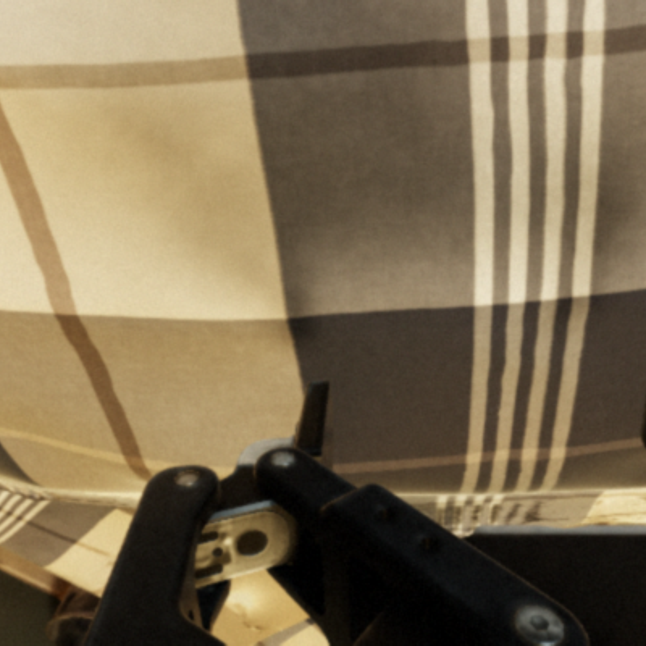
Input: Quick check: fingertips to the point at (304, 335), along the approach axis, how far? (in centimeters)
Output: Looks like 2.0 cm.
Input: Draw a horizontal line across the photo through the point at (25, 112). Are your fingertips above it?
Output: No.
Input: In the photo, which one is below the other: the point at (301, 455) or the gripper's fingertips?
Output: In the photo, the point at (301, 455) is below the gripper's fingertips.
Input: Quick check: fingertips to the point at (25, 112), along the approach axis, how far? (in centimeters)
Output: Looks like 1.2 cm.
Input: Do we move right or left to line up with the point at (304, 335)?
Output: My answer: left.
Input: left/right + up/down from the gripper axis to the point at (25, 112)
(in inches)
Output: The gripper should go 5.2 in left and 3.0 in up.
